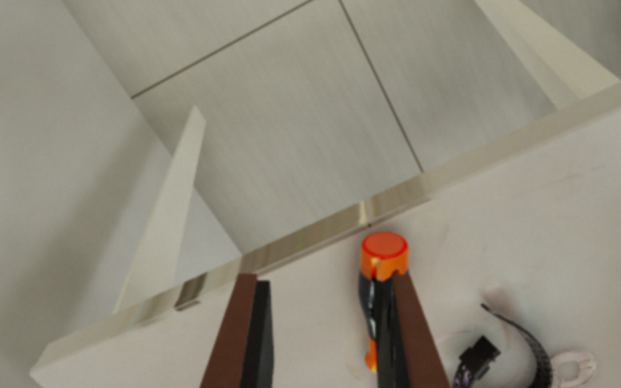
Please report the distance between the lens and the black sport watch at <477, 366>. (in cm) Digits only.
38.6
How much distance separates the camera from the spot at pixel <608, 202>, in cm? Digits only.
35.2
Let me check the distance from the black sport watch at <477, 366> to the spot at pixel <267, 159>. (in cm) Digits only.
80.3
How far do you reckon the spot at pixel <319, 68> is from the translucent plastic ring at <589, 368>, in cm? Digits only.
75.6
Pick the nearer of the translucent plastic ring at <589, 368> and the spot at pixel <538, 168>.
spot at pixel <538, 168>
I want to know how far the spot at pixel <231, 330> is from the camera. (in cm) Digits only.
11.0
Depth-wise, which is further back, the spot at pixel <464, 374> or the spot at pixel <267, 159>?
spot at pixel <267, 159>
